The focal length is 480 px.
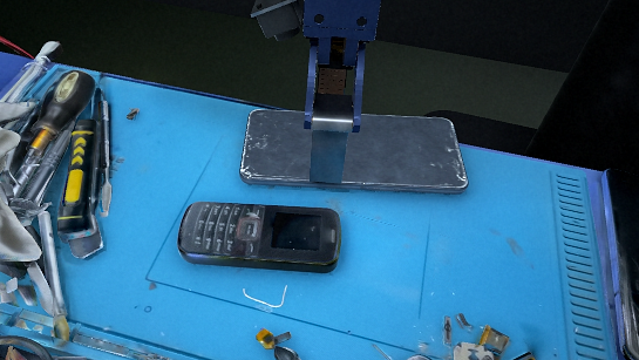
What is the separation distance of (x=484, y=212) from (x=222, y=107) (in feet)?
0.723

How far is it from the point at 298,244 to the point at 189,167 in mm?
111

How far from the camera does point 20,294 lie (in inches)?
10.75

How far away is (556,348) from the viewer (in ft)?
0.901

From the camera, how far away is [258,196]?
0.333 metres

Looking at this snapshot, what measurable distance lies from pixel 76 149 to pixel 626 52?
1.842 ft

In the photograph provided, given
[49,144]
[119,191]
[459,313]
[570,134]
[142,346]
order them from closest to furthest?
[142,346] < [459,313] < [119,191] < [49,144] < [570,134]

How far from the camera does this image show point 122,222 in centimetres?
31.1

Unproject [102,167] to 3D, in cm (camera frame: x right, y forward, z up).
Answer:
(-15.6, 33.5, 0.9)

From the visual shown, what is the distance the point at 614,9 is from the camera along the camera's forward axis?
1.788 ft

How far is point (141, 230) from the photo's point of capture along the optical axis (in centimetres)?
30.8

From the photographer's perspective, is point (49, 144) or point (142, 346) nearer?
point (142, 346)

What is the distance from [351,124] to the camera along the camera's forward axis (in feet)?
0.868

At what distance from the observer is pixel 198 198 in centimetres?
32.8

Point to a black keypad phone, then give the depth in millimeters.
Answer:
[319, 244], 294 millimeters

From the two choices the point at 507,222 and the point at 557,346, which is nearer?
the point at 557,346

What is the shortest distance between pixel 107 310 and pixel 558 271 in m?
0.278

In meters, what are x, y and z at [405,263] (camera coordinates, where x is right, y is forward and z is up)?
(0.054, 0.305, -0.053)
